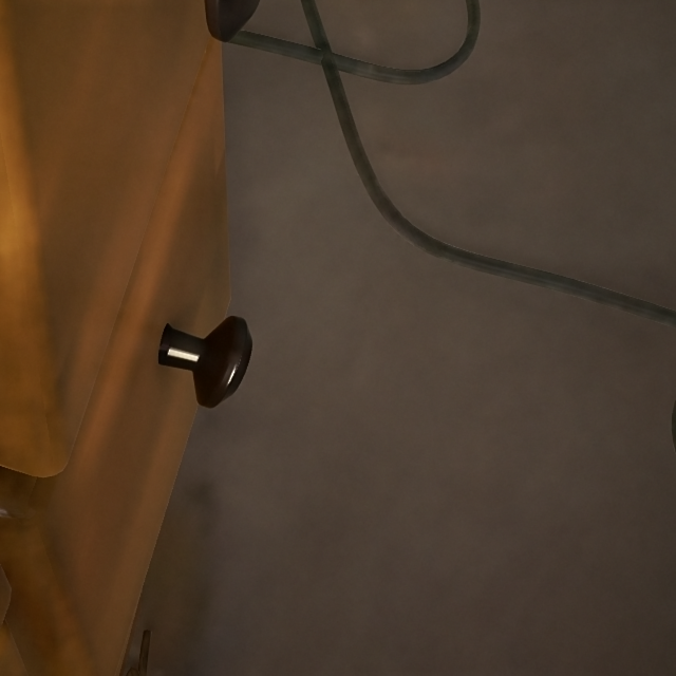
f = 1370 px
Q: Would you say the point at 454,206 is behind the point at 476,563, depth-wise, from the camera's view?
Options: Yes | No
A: Yes
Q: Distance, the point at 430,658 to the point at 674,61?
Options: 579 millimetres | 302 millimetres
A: 579 millimetres
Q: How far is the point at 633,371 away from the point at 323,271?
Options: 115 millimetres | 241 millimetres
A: 241 millimetres
